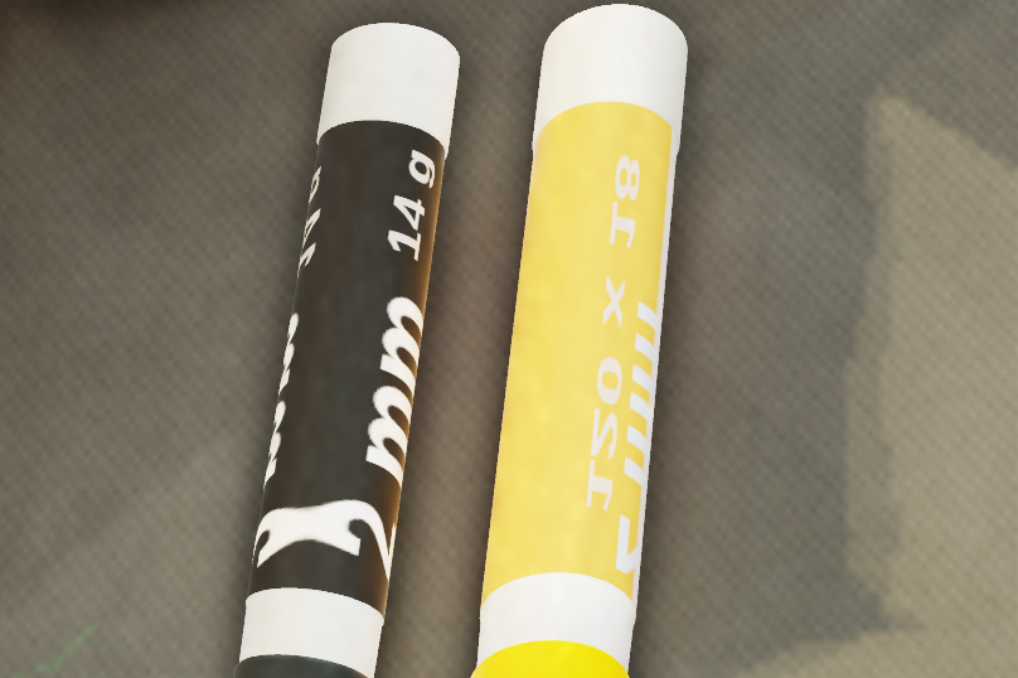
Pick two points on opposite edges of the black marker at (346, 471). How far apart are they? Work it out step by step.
Actual span ≈ 1.6 cm
Edge pixels: (268, 461), (403, 480)
Span in pixels = √((403 - 268)² + (480 - 461)²) = 136 px
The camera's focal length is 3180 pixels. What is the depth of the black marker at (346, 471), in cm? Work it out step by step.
Depth = focal length × actual span / span in pixels = 3180 × 1.6 / 136 = 37.4 cm
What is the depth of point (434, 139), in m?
0.40
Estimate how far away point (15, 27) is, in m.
0.43
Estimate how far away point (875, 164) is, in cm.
40.8
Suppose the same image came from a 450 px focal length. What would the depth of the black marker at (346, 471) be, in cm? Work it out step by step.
Depth = focal length × actual span / span in pixels = 450 × 1.6 / 136 = 5.3 cm
